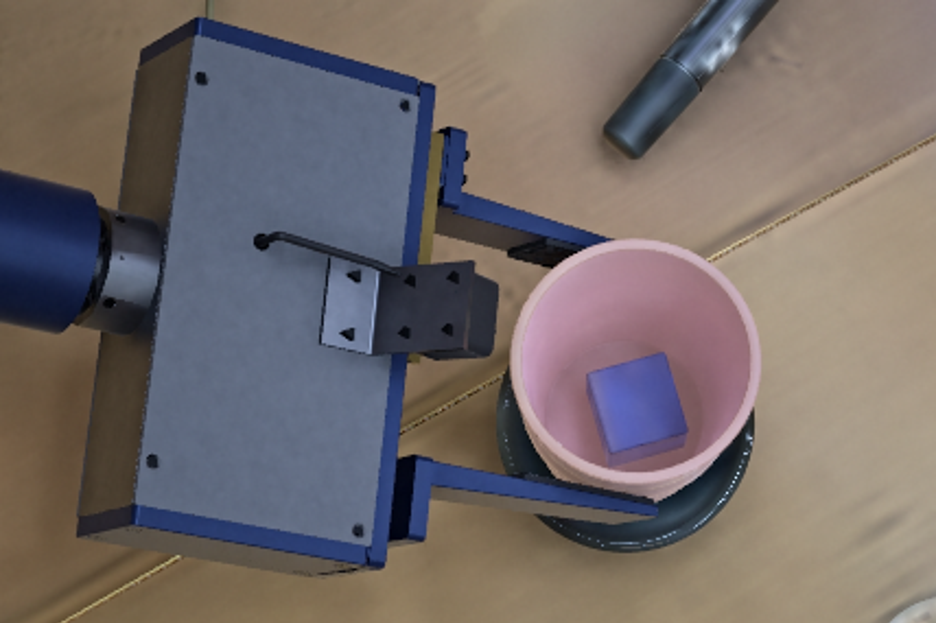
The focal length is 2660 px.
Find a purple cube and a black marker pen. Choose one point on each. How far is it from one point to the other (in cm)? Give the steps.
Purple cube: pixel (630, 392), depth ≈ 90.8 cm
Black marker pen: pixel (716, 22), depth ≈ 98.1 cm
Gap in the image plane ≈ 13.9 cm
Depth gap = 98.1 - 90.8 = 7.3 cm
Distance = √(gap in the image plane² + depth gap²) = √(13.9² + 7.3²) = 15.7 cm
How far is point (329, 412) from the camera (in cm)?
79.5
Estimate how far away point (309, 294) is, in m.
0.797
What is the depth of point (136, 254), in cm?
77.3
